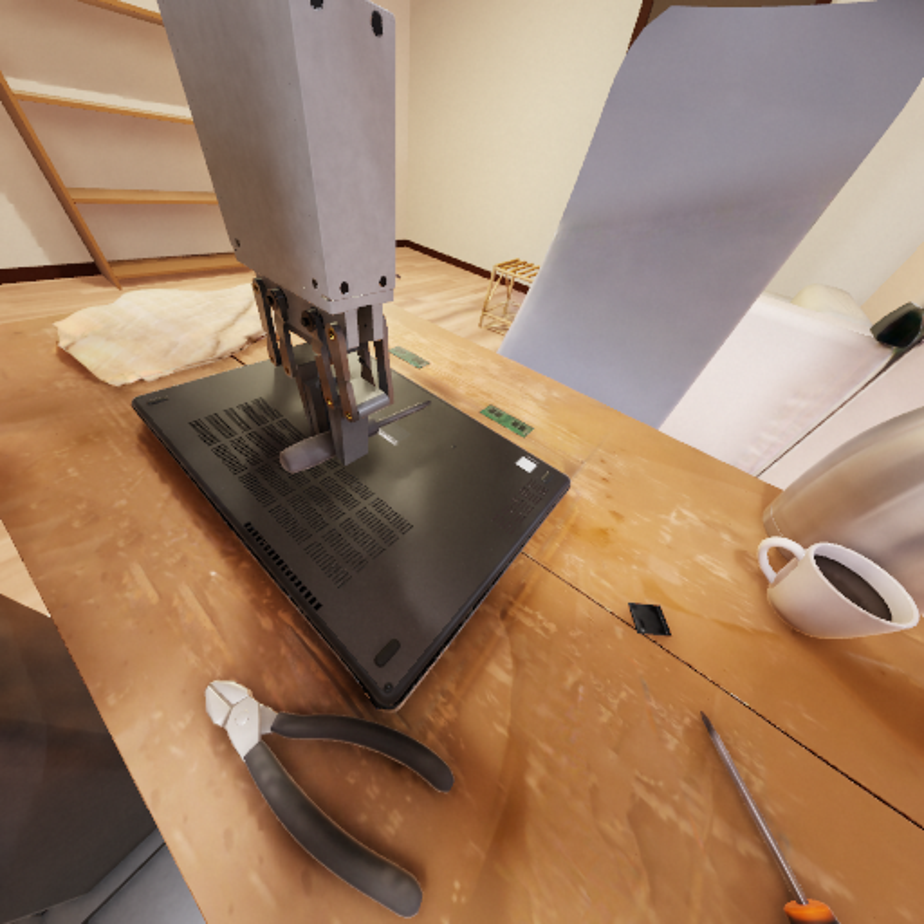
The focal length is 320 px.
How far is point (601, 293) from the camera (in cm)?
62.7
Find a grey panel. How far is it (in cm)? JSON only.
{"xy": [729, 91], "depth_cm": 44.0}
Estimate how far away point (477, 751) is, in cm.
18.7
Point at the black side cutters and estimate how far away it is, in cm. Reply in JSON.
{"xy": [370, 868], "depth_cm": 14.1}
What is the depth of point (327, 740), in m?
0.18
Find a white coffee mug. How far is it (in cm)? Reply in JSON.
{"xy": [870, 601], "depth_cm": 24.6}
